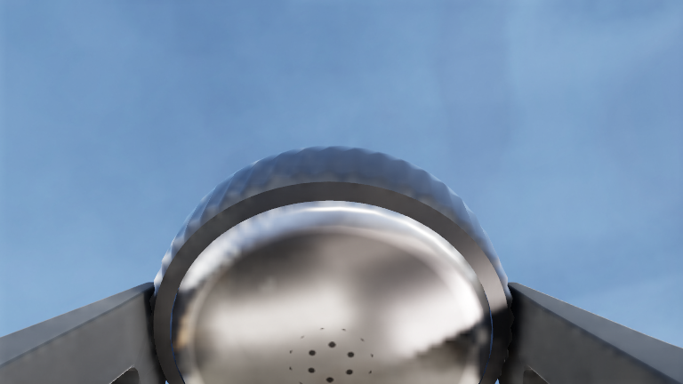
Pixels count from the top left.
Query: Need depth of the spot at pixel (306, 370) from the camera. Answer in a sentence.
Result: Measured from the camera, the spot at pixel (306, 370) is 7.5 cm away.
Query: Please compute the straight-line distance between the spot at pixel (395, 238) and the spot at pixel (306, 370). Answer in a sentence.
Result: The segment joining the spot at pixel (395, 238) and the spot at pixel (306, 370) has a length of 2.5 cm.
Query: What's the range from the camera to the spot at pixel (231, 194)? Tell me briefly.
Result: The depth of the spot at pixel (231, 194) is 7.0 cm.
Query: How far does the spot at pixel (283, 234) lie from the point of view of this shot? Answer in a sentence.
Result: By my estimate, the spot at pixel (283, 234) is 6.8 cm from the camera.
